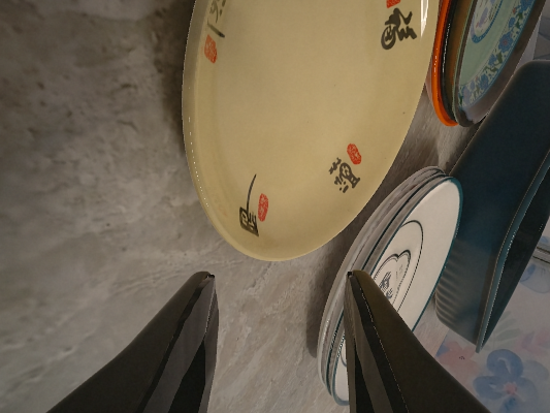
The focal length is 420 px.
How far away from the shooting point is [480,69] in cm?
28.6

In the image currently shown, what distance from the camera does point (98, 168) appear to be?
0.12 meters

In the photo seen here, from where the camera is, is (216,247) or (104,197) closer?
(104,197)

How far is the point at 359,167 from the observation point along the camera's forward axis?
21.6 cm

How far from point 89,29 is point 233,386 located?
187 mm

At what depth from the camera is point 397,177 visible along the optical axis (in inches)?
11.46

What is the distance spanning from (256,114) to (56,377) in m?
0.11

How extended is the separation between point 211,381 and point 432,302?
0.53 metres

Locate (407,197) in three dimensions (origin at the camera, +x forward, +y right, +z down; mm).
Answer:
(244, 79, -5)

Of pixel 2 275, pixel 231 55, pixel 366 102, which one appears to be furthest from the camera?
pixel 366 102

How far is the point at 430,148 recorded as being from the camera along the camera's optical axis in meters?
0.32

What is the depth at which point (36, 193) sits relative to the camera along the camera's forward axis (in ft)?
0.36

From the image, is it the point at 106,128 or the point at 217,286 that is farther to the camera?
the point at 217,286

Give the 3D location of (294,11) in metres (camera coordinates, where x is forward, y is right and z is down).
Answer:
(0.146, 0.007, -0.069)

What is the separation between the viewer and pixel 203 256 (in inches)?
6.57

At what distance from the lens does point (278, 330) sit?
0.789 feet

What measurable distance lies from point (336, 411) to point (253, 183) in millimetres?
323

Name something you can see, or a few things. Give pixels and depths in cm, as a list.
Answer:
- blue patterned plate [490,42]: 28.2 cm
